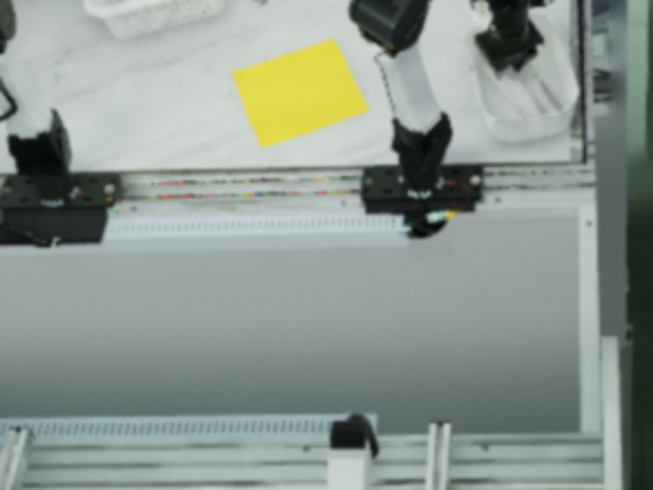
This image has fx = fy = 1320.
the white tray at (549, 59) depth estimate - 230 centimetres
the yellow square sheet at (281, 83) observed depth - 237 centimetres
the spot at pixel (117, 125) camera distance - 238 centimetres
the spot at pixel (179, 90) camera depth - 241 centimetres
the spot at pixel (83, 206) camera distance - 225 centimetres
the spot at pixel (306, 482) distance from viewpoint - 188 centimetres
distance the white tray at (549, 59) to the yellow square sheet at (281, 83) - 48 centimetres
depth to the spot at pixel (491, 92) - 227 centimetres
